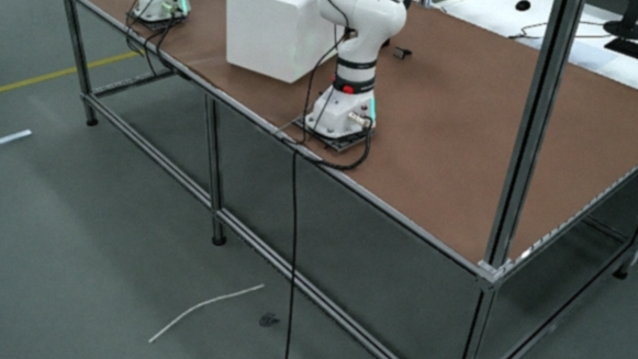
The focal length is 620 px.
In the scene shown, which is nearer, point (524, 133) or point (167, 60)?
point (524, 133)

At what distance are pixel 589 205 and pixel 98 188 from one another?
208.2 cm

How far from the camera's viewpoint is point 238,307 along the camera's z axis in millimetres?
2288

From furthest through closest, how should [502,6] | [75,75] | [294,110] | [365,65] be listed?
1. [75,75]
2. [502,6]
3. [294,110]
4. [365,65]

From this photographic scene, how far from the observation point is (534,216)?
1.583 meters

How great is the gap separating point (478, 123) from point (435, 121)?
13.7 centimetres

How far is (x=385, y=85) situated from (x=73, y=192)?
60.36 inches

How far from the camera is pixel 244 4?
2.003 metres

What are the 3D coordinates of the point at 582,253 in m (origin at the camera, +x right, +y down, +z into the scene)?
(1.120, 0.312, 2.615)

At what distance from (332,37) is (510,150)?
0.768 meters

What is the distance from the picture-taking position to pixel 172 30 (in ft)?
7.929

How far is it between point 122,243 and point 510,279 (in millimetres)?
1573

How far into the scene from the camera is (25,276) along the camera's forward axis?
2.368 m

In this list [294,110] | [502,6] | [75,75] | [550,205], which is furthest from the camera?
[75,75]

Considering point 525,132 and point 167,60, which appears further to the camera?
point 167,60

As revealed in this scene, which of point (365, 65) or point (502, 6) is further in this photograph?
point (502, 6)

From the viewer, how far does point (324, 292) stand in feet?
7.769

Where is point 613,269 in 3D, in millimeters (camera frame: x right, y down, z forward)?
(1099, 336, 2296)

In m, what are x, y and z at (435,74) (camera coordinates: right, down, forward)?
(0.422, -0.382, 2.219)

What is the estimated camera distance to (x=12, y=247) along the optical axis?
97.93 inches

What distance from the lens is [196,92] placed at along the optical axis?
3.572 metres

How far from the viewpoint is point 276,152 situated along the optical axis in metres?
3.120

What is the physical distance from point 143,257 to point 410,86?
4.084ft
